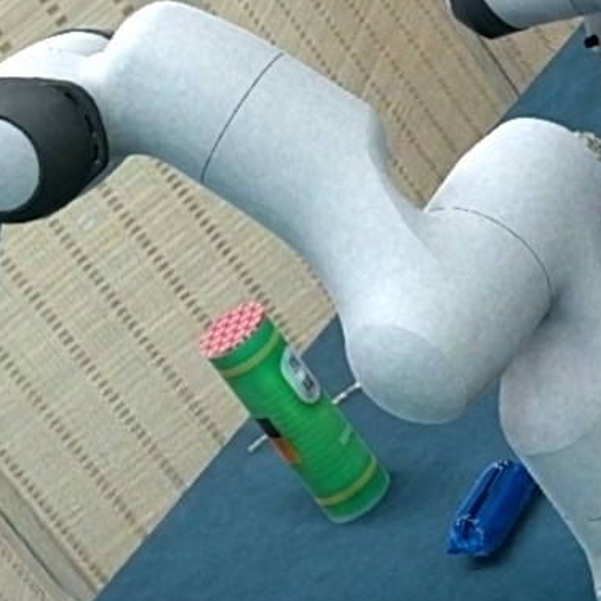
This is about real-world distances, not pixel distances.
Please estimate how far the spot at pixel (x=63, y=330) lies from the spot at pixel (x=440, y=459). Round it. 0.6 meters.
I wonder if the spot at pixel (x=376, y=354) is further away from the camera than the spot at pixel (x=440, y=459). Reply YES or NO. NO.
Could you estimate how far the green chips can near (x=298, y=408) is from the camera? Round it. 2.7 meters.
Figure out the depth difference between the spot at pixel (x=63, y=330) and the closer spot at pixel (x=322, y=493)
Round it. 0.5 meters.
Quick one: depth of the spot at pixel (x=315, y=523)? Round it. 2.7 meters.
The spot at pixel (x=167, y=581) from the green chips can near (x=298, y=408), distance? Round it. 0.3 meters.
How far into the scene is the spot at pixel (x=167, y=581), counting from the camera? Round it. 2.8 meters.
